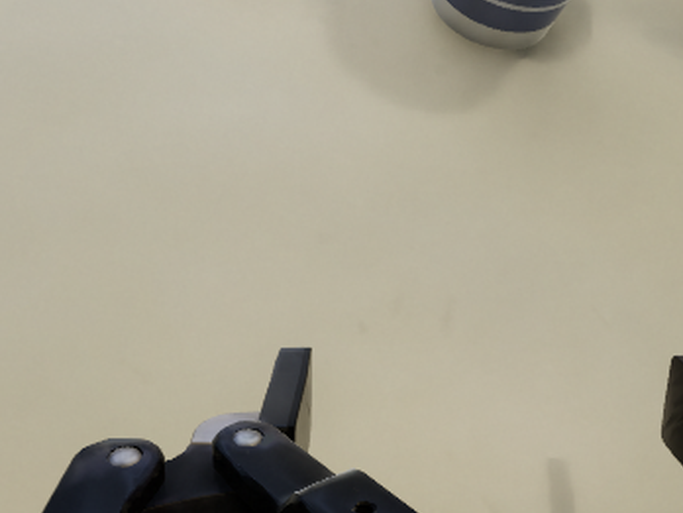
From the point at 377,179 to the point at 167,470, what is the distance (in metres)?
0.177

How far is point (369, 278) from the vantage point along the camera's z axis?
249 mm

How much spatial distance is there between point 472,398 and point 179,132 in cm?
14.7

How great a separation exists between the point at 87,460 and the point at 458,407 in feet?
0.488

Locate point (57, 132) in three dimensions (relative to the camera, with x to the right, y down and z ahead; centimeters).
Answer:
(-10.6, -4.6, 25.4)

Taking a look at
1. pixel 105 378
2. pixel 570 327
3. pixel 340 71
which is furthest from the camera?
pixel 340 71

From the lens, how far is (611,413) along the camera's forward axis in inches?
9.46

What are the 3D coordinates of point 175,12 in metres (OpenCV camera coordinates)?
(-0.072, -0.106, 0.297)

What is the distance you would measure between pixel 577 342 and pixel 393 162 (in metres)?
0.099

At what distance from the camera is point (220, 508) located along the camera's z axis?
0.108 meters

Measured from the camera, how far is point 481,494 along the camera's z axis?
0.714 feet

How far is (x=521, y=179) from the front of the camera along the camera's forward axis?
0.286 meters

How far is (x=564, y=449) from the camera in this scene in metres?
0.230

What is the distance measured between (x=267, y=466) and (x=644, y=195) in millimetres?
245

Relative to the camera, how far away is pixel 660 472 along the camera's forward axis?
23.3 cm

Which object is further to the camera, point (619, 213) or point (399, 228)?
point (619, 213)

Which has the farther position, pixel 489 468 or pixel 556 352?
pixel 556 352

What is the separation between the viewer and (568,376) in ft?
0.802

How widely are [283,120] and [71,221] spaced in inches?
3.61

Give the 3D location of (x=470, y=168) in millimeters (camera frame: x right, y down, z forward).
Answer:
(53, -37, 284)

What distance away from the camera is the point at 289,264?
24.5 cm

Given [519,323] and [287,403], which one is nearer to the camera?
[287,403]

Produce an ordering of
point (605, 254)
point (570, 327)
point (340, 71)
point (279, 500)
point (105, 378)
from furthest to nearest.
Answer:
1. point (340, 71)
2. point (605, 254)
3. point (570, 327)
4. point (105, 378)
5. point (279, 500)
